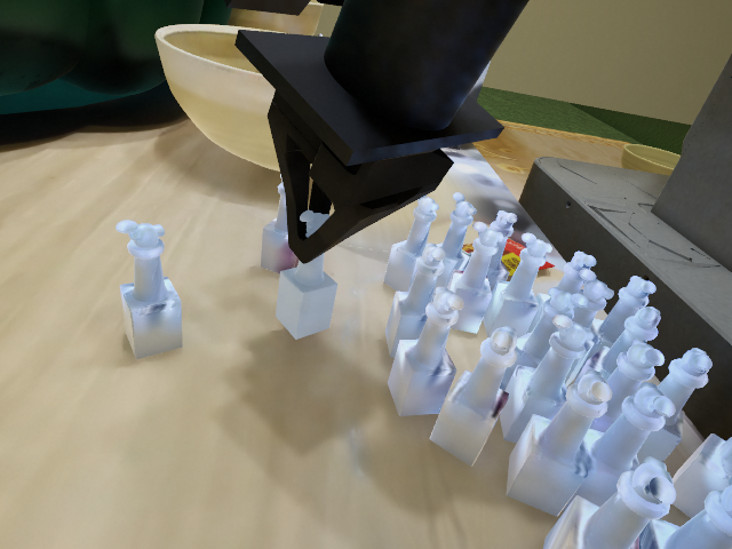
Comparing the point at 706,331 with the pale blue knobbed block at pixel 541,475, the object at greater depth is the point at 706,331.
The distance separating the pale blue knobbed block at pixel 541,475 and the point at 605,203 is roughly 48.3cm.
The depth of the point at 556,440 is 19.7cm.
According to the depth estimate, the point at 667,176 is 75.9cm from the camera.
